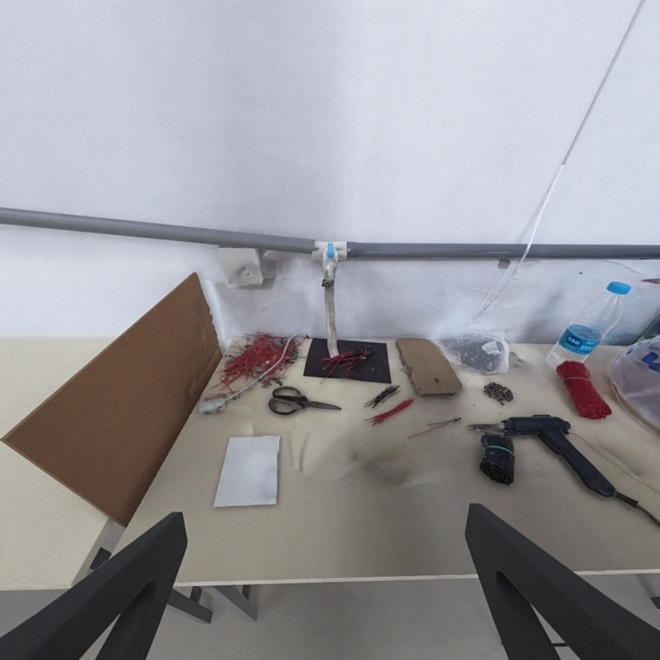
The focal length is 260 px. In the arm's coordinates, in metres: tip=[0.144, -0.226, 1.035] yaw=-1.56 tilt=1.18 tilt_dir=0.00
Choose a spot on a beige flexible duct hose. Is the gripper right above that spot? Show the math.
Beige flexible duct hose: at (330, 345)
Where the gripper would land: (322, 658)
Error right in the picture ≈ 0.008 m
Error up in the picture ≈ 0.366 m
Picture right, in the arm's axes = (cos(yaw), sin(yaw)) = (cos(-1.56), sin(-1.56)) = (0.011, -1.000)
Picture up, in the arm's axes = (-sin(yaw), cos(yaw)) = (1.000, 0.011)
Move = error right · picture right + error up · picture up = 0.008 · (0.011, -1.000) + 0.366 · (1.000, 0.011) = (0.366, -0.004) m
Target = tip + move = (0.144, -0.226) + (0.366, -0.004) = (0.510, -0.230) m
Length of the move = √(0.366² + (-0.004)²) = 0.366 m
Lined up (within 0.02 m)? 0.366 ≥ 0.02, so no
